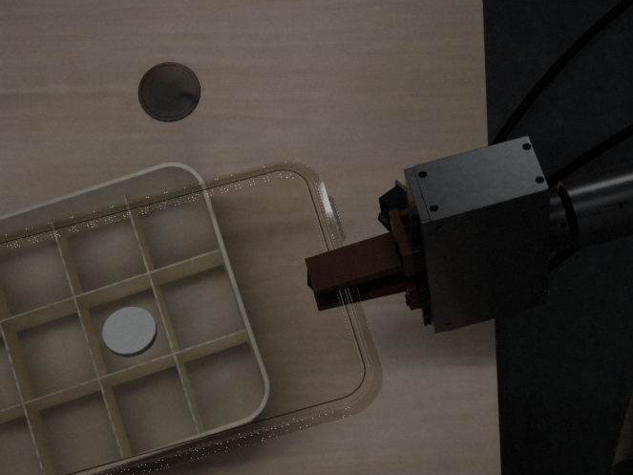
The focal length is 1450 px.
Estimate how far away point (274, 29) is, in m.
1.162
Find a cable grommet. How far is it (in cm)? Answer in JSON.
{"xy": [162, 101], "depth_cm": 114.8}
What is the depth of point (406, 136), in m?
1.144
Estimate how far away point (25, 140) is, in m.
1.145
